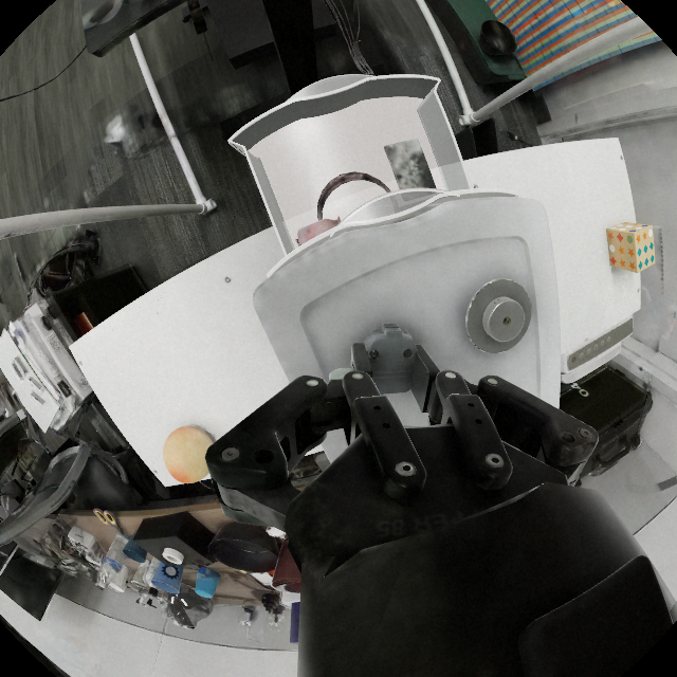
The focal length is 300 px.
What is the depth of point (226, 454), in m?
0.075
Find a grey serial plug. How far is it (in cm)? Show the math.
Pixel: (389, 362)
Opposite edges: (384, 323), (402, 392)
Span in the image = √((402 − 384)² + (392 − 323)²) = 71 px
Actual span ≈ 3.9 cm
Depth = focal length × actual span / span in the image = 300 × 3.9 / 71 = 16.5 cm
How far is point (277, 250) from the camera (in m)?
0.312
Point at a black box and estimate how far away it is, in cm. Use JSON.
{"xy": [172, 526], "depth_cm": 53.7}
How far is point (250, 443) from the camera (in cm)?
8.1
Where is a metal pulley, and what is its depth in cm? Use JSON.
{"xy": [502, 303], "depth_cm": 14.4}
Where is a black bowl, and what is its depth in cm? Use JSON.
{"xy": [500, 35], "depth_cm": 57.0}
